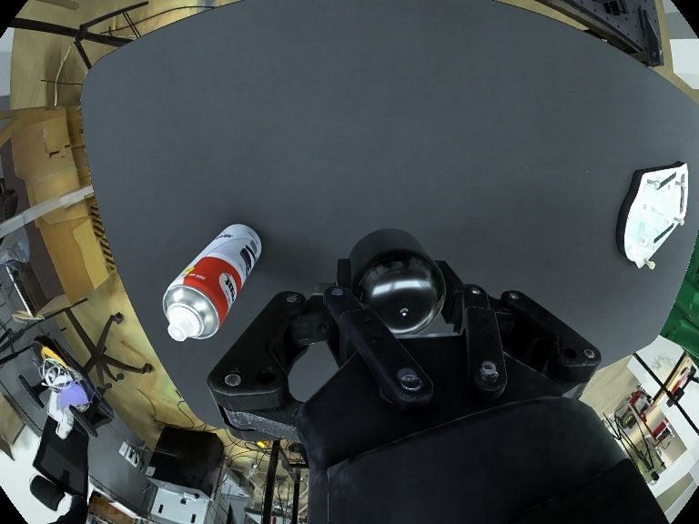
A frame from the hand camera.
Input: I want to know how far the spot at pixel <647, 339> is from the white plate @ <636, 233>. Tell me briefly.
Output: 19.7 in or so.
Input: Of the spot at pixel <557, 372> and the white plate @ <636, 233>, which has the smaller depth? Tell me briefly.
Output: The spot at pixel <557, 372>, by the look of it.
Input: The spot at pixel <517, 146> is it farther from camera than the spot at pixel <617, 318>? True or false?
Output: False
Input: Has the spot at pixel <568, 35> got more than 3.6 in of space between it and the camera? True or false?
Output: True
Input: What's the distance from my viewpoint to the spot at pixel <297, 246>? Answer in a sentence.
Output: I'd estimate 12.8 in.
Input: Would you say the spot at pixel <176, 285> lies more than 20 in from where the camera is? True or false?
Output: False
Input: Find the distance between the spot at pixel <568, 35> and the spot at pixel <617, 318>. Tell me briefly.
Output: About 22.1 in apart.
